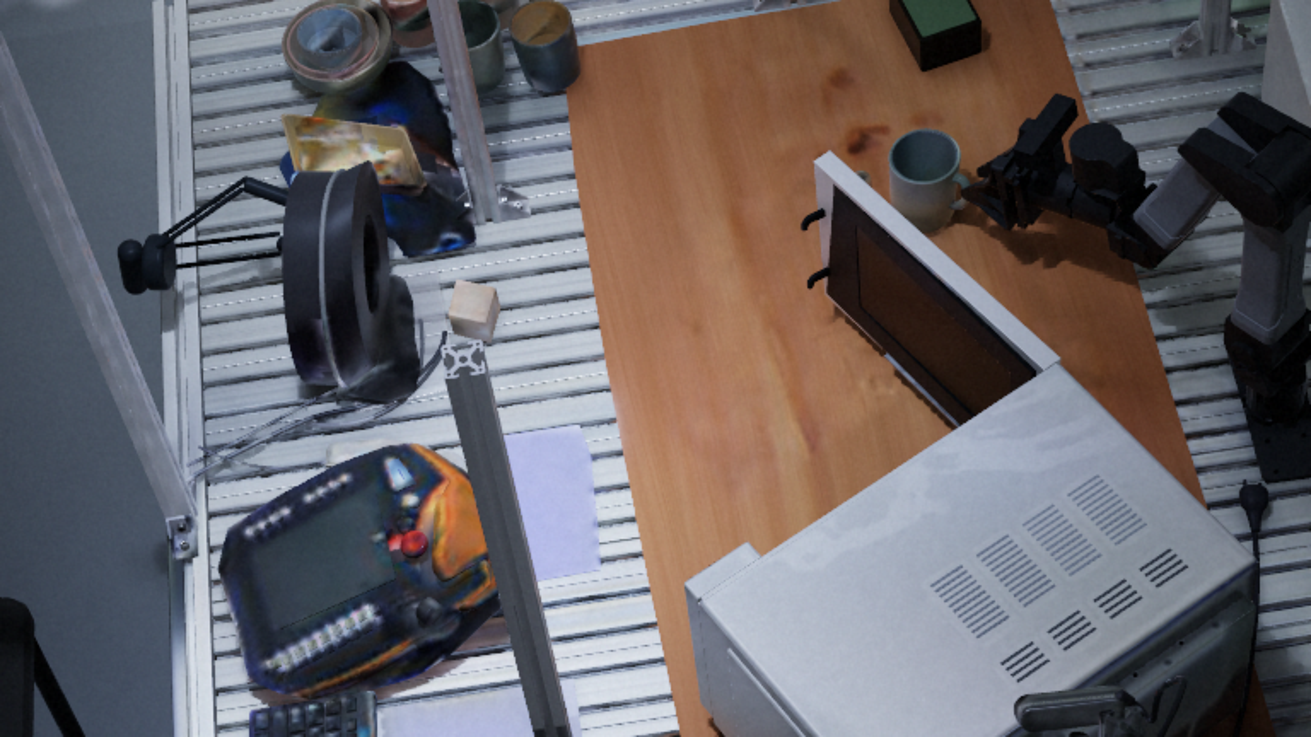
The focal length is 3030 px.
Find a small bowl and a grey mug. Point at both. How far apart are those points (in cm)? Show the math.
Small bowl: pixel (332, 46), depth ≈ 369.5 cm
Grey mug: pixel (910, 176), depth ≈ 348.9 cm
Gap in the image plane ≈ 70.9 cm
Depth gap = 369.5 - 348.9 = 20.6 cm
Distance = sqrt(gap in the image plane^2 + depth gap^2) = sqrt(70.9^2 + 20.6^2) = 73.8 cm
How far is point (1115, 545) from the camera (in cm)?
289.8
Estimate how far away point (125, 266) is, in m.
3.397
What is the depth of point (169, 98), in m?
3.719
